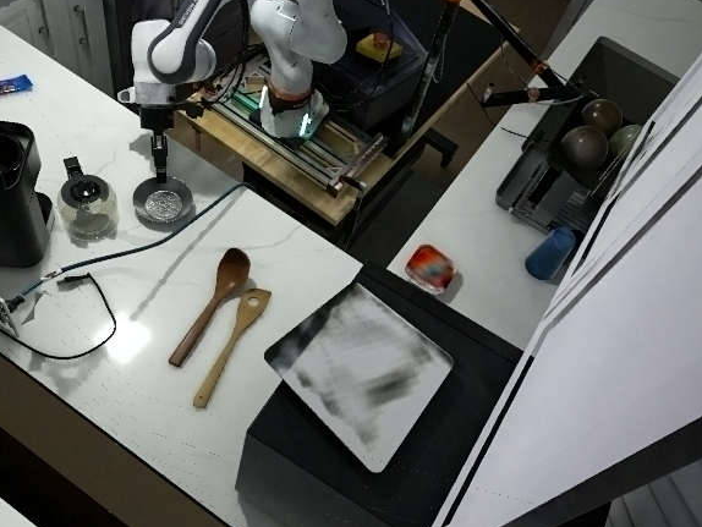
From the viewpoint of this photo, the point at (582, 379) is 0.65 metres away.
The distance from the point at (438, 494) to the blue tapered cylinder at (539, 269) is 0.81 metres.
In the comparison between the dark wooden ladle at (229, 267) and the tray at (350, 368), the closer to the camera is the tray.
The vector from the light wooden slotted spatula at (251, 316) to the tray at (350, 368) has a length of 0.47 metres.
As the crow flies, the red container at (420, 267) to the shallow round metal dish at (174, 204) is 0.59 metres.
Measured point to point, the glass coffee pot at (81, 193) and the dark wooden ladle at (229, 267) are 0.34 metres apart.
